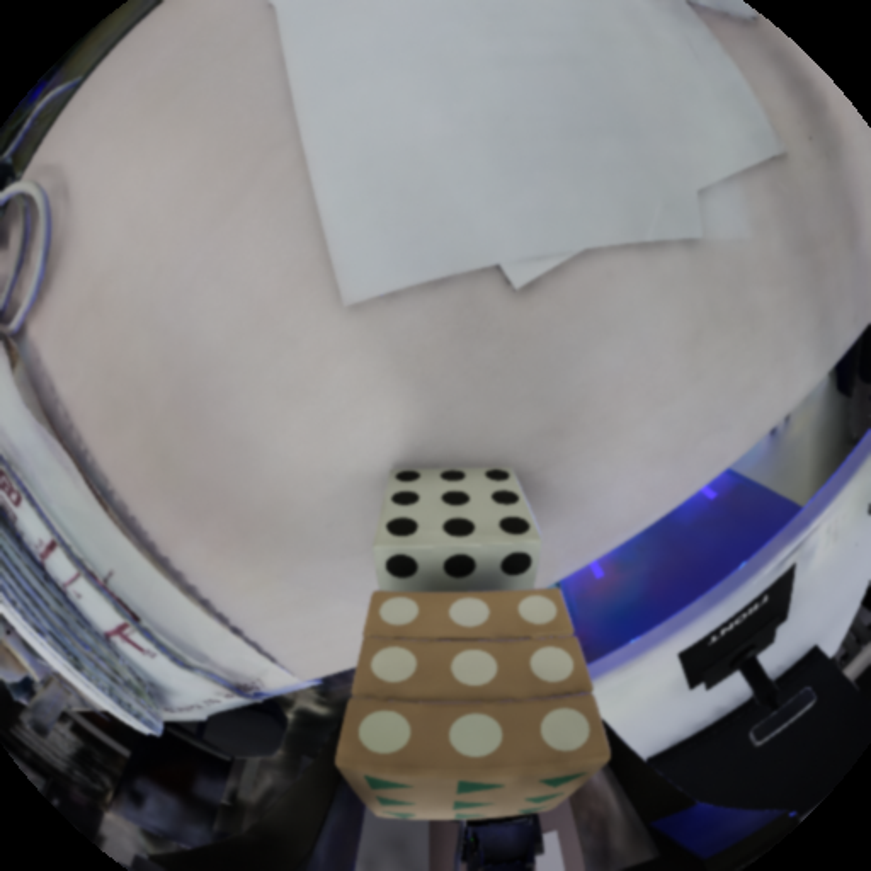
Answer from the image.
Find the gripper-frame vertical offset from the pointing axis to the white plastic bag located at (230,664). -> 0.14 m down
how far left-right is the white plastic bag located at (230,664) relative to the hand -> 0.17 m to the left
